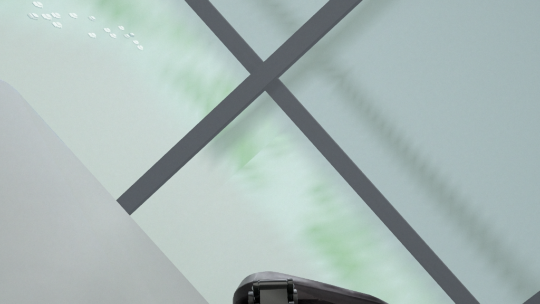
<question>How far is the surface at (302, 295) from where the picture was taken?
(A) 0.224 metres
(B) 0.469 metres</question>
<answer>B</answer>
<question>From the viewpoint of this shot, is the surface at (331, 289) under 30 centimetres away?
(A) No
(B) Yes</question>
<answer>A</answer>
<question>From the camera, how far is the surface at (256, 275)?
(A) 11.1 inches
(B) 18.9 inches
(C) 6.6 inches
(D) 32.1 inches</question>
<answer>B</answer>
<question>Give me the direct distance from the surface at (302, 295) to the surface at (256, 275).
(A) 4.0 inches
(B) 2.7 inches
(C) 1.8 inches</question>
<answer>C</answer>
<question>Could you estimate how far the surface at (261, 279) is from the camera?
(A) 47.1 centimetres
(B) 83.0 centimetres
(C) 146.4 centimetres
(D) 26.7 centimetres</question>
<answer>A</answer>
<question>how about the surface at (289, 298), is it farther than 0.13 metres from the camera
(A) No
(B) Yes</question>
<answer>B</answer>
